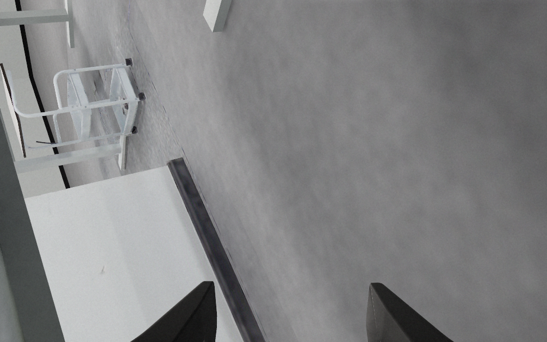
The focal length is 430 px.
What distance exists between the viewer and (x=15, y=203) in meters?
0.587

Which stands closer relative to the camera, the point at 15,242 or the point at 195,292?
the point at 195,292

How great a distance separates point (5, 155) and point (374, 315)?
0.656 metres

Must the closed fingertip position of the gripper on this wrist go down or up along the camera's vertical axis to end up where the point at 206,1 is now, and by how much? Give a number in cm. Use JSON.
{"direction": "up", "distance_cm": 57.4}

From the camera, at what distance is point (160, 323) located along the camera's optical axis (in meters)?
0.083

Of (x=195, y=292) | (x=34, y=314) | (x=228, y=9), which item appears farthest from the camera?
(x=228, y=9)

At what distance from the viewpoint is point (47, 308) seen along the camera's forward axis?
537 mm

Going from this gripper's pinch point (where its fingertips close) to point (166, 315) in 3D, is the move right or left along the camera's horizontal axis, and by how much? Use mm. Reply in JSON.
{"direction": "left", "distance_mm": 26}

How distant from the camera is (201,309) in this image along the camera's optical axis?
9.4 cm

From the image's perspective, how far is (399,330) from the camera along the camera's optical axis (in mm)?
82

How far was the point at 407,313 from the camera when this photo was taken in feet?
0.288

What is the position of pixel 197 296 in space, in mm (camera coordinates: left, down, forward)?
(17, 28, 97)

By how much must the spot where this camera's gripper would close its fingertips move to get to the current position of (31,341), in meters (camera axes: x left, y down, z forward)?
(0.293, 0.168, 0.402)

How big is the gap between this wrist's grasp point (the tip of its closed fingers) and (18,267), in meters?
0.553

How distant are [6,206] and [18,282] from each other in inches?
4.28

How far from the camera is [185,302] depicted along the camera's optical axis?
3.70 inches

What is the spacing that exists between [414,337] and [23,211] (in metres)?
0.626

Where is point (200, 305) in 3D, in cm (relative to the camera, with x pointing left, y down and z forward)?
(1.6, 2.9, 9.3)

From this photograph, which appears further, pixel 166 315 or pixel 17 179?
pixel 17 179

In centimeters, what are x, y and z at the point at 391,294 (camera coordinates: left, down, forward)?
(-2.7, 2.8, 9.9)

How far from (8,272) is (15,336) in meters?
0.129

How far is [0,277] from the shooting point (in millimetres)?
459

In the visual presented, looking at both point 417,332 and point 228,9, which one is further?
point 228,9

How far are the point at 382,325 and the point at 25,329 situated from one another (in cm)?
55.4

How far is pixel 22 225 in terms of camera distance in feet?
1.889

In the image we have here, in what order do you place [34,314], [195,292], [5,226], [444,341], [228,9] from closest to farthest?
[444,341] → [195,292] → [34,314] → [5,226] → [228,9]
